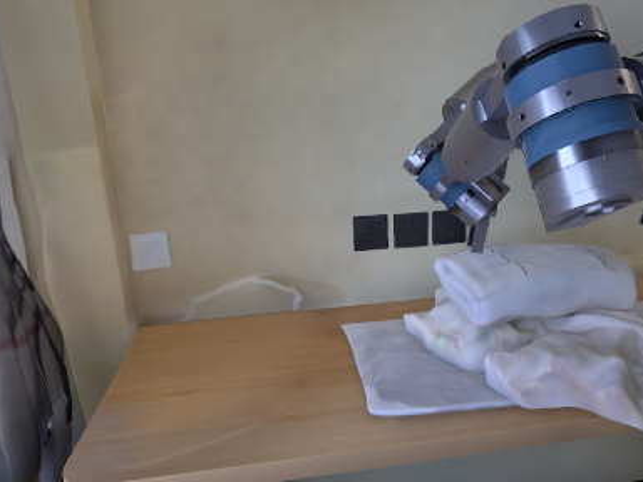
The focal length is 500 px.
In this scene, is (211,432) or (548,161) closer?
(548,161)

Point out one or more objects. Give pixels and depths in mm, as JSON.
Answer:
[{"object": "folded white towel", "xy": [534, 276], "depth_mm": 928}, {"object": "crumpled white towel", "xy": [581, 369], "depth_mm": 823}, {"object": "white square", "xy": [141, 250], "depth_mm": 1187}]

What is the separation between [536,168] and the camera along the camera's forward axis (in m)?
0.385

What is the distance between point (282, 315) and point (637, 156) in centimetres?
99.3

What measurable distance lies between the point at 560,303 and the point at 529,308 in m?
0.073

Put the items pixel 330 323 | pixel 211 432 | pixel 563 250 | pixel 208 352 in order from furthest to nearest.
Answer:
pixel 330 323 → pixel 208 352 → pixel 563 250 → pixel 211 432

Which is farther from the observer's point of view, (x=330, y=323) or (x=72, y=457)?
(x=330, y=323)

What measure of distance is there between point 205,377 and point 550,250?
0.733m

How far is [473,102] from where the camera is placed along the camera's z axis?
511mm

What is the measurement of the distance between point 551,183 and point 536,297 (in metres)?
0.635

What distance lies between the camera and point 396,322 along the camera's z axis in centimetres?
115.3

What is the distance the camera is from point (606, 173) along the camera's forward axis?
34.8cm

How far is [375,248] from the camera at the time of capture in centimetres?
124.7

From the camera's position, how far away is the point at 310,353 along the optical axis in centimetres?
105.1

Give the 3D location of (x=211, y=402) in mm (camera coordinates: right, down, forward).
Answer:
(-195, 288, 897)

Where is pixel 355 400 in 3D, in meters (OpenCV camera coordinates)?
(0.060, 0.279, 0.875)

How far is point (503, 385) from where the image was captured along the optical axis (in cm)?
83.5

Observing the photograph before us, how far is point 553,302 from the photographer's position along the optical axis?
3.150 feet
